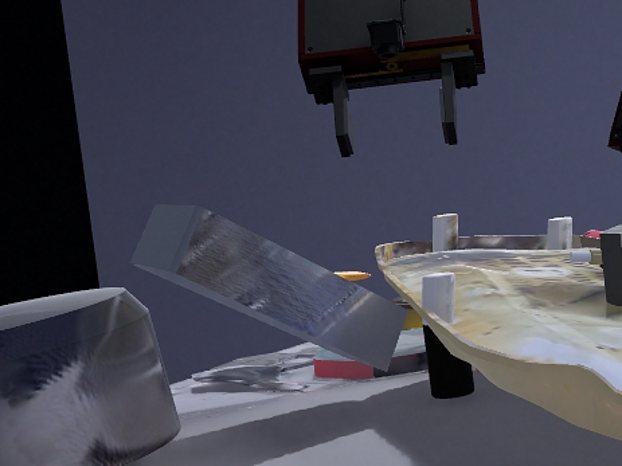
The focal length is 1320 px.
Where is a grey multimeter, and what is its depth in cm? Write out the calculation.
Pixel: (306, 301)
Edge pixels: (143, 230), (400, 333)
Apparent size = sqrt((400 - 143)^2 + (333 - 230)^2) = 277 px
Actual size: about 14.5 cm
Depth = focal length * actual size / apparent size = 1320 * 14.5 / 277 = 69.1 cm
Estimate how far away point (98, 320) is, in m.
0.59
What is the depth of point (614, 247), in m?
0.66
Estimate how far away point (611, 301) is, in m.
0.67
